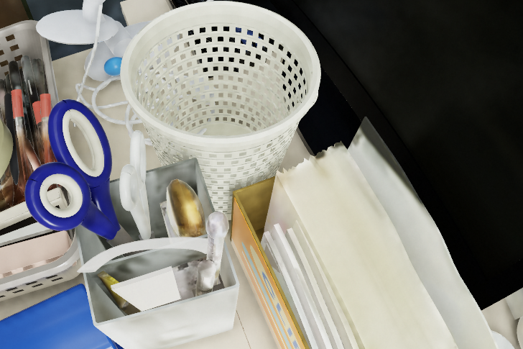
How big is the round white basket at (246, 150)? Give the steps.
Real size: about 14.2 cm
Edges: (159, 159), (281, 15)
Apparent size = sqrt((281 - 159)^2 + (159 - 15)^2) = 189 px
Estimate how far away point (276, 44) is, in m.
0.328
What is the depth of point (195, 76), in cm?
37.7
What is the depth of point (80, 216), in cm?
24.8
